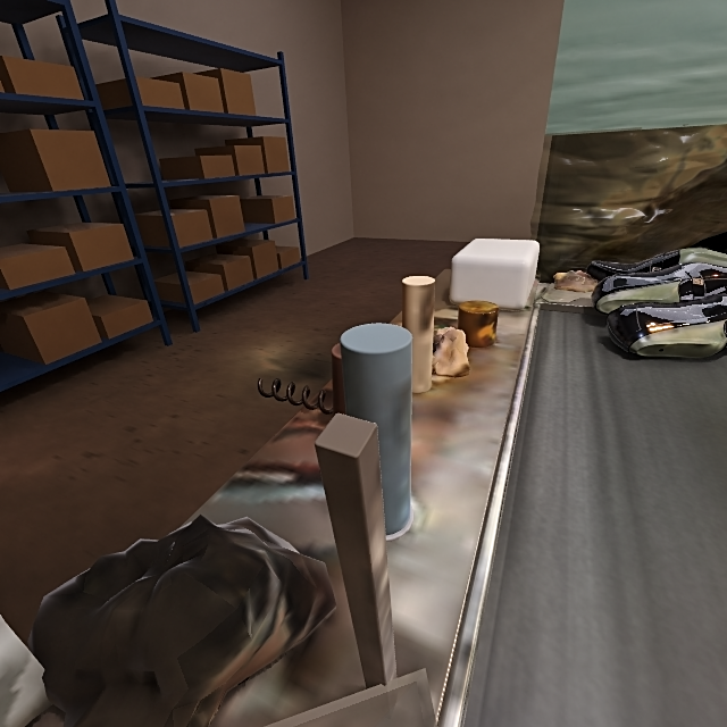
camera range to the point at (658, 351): 582 mm
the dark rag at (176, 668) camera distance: 196 mm
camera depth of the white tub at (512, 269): 740 mm
